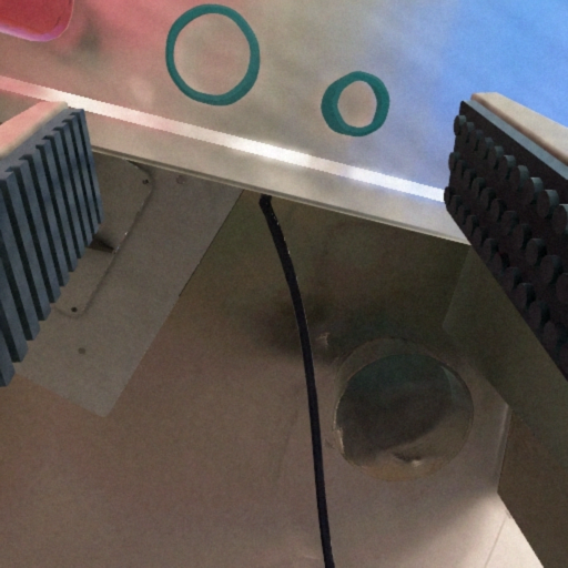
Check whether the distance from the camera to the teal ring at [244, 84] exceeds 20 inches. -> no
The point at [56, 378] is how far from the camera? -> Roughly 931 millimeters.
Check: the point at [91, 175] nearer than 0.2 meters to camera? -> yes
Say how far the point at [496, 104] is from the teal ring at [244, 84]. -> Roughly 145 millimeters in a straight line.
